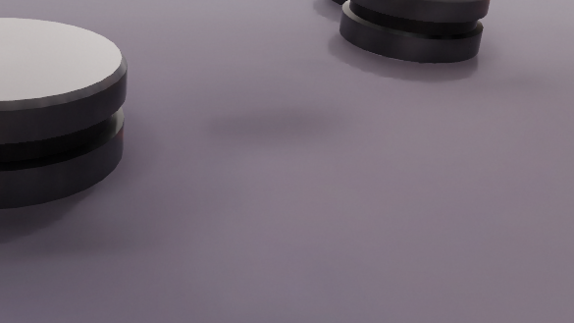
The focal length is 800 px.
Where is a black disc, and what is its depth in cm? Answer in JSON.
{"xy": [452, 2], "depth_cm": 17.0}
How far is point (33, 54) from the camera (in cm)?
11.2
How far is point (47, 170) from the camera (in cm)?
10.4
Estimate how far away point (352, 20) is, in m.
0.179
